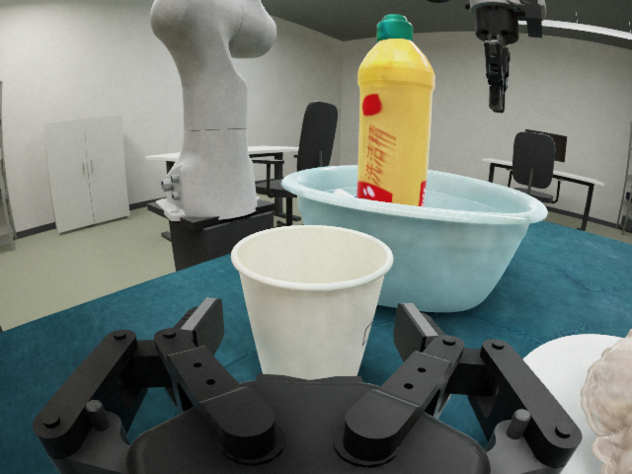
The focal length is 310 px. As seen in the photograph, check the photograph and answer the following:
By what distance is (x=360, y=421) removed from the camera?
0.06 meters

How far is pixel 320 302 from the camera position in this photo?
11.4cm

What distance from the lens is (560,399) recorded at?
0.415ft

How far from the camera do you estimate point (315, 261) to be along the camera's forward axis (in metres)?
0.18

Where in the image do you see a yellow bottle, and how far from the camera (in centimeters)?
[397,81], 19.6 centimeters

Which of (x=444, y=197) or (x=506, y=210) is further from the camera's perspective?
(x=444, y=197)

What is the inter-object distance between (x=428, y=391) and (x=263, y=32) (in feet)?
1.86

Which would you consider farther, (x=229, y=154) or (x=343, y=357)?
(x=229, y=154)

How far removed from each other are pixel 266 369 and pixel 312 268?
0.07 m

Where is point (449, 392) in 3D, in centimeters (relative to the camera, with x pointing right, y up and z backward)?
(5.0, -5.8, -9.8)

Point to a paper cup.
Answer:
(288,304)

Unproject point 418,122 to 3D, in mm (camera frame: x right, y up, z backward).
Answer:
(75, 83, -209)

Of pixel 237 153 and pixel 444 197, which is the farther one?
pixel 237 153

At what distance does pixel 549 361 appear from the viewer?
0.15 m

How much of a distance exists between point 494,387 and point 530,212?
0.490 ft

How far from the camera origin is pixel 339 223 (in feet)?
0.72

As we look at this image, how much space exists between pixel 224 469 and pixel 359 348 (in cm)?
9.9

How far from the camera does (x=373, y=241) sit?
0.16 metres

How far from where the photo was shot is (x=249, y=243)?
6.13 inches
